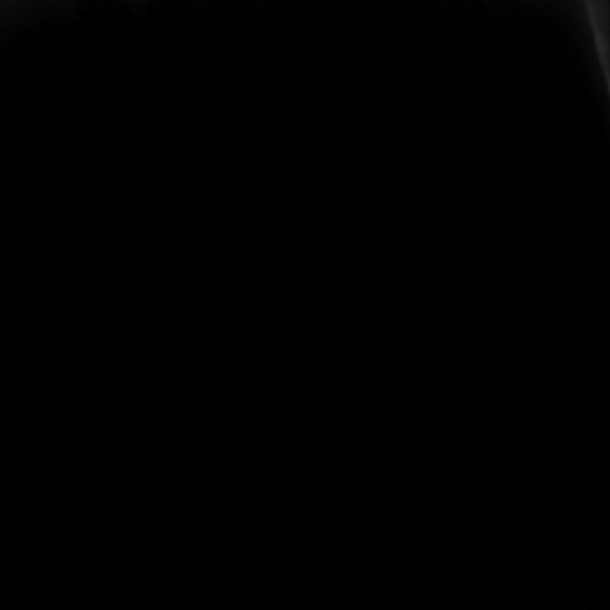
<question>What depth would a depth sensor at the camera report for pixel (596, 37) (cm)?</question>
<answer>About 241 centimetres.</answer>
<question>Is it the case that pixel (214, 135) is closer to the camera than pixel (139, 461)? Return a boolean.</question>
<answer>False</answer>
<question>Depth estimate for pixel (478, 555), please. Answer in cm.</question>
<answer>It's 189 centimetres away.</answer>
<question>the depth at pixel (574, 361) (cm)?</question>
<answer>Somewhere near 213 centimetres.</answer>
<question>So how far away from us is pixel (493, 521) in this picture (cm)?</question>
<answer>Maybe 193 centimetres.</answer>
